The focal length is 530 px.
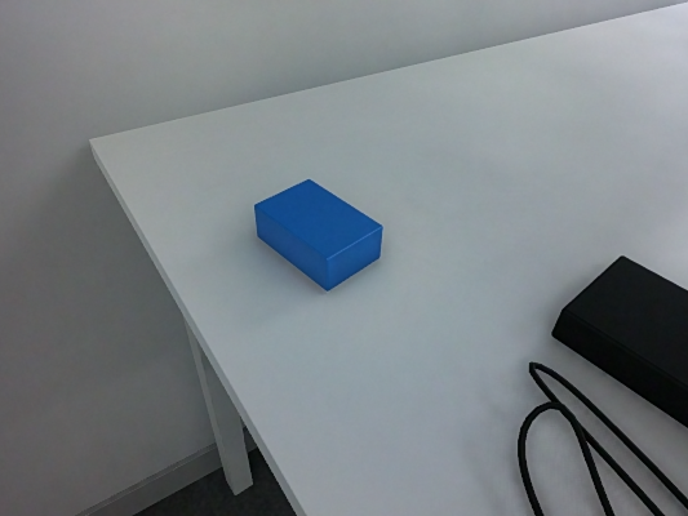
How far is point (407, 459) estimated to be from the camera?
306 mm

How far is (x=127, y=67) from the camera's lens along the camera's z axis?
547mm

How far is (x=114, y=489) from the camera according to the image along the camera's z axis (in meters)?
0.948

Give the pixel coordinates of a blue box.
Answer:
(296, 221)

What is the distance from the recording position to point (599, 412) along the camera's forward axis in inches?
12.63

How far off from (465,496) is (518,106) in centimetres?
51.4

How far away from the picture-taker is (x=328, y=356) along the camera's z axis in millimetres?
361

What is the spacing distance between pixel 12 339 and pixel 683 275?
2.406 feet

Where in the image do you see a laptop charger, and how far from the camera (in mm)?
(648,315), 355 mm

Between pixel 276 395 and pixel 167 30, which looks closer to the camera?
pixel 276 395

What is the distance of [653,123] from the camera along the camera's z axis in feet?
2.089

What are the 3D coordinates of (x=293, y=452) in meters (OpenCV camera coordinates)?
(-0.029, 0.113, 0.309)

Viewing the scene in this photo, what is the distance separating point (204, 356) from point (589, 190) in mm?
537

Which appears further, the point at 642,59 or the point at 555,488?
the point at 642,59

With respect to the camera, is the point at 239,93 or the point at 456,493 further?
the point at 239,93

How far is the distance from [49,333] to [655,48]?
0.990 meters

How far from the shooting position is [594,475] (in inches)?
10.90

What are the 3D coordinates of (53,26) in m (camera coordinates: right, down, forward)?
(-0.266, -0.213, 0.492)

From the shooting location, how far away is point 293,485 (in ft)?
0.964
